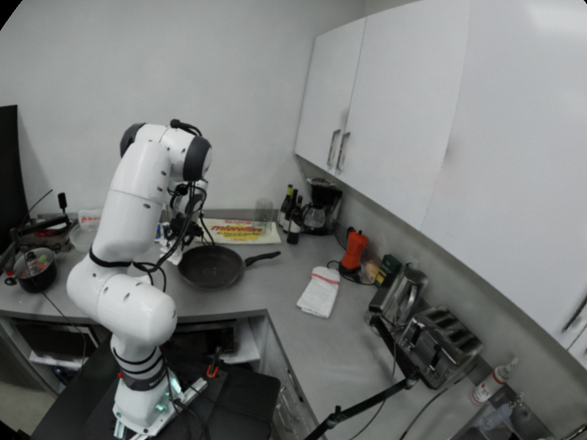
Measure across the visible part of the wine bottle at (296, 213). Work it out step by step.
True size ~ 30.2 cm
Edge pixels: (291, 244), (300, 195)
Size in the image = sqrt((300 - 291)**2 + (244 - 195)**2) = 50 px
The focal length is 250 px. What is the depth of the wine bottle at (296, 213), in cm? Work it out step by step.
Depth = focal length * true size / size in the image = 250 * 30.2 / 50 = 151.0 cm
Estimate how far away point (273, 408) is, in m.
0.564
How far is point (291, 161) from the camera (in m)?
1.580
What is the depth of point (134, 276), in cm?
94.7
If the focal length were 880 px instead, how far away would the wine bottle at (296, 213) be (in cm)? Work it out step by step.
Depth = focal length * true size / size in the image = 880 * 30.2 / 50 = 531.5 cm
